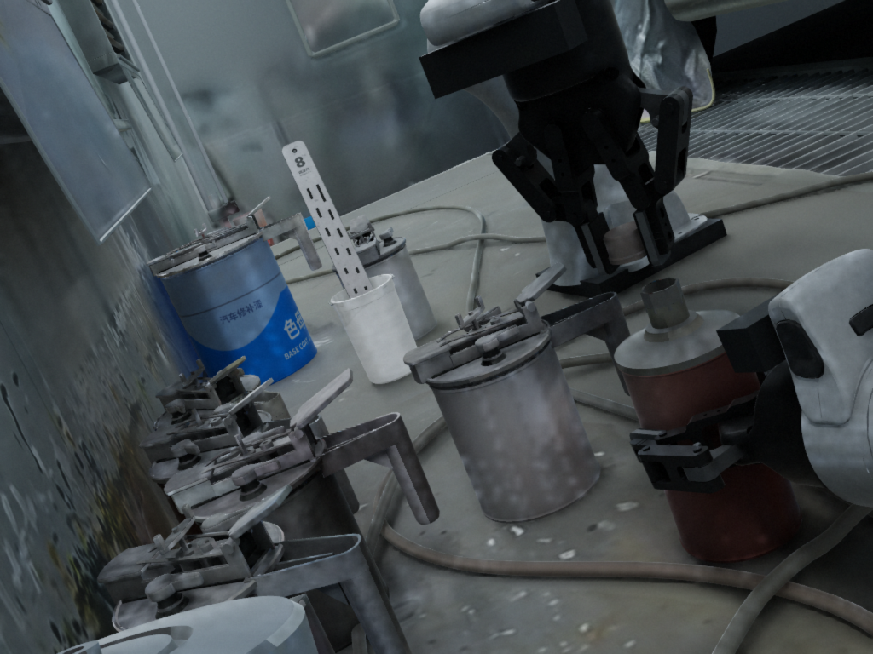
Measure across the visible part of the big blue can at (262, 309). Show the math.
Physical size ≈ 24.4 cm
Endpoints: (218, 230), (297, 371)
Size in the image = √((297 - 218)² + (371 - 230)²) = 162 px
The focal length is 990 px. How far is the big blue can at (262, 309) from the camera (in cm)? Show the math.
Distance = focal length × physical size / size in the image = 990 × 24.4 / 162 = 149.1 cm
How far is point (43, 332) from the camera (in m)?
0.796
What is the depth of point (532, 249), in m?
1.652
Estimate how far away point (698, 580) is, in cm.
64.1
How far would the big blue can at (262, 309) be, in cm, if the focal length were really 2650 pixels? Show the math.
Distance = focal length × physical size / size in the image = 2650 × 24.4 / 162 = 399.1 cm
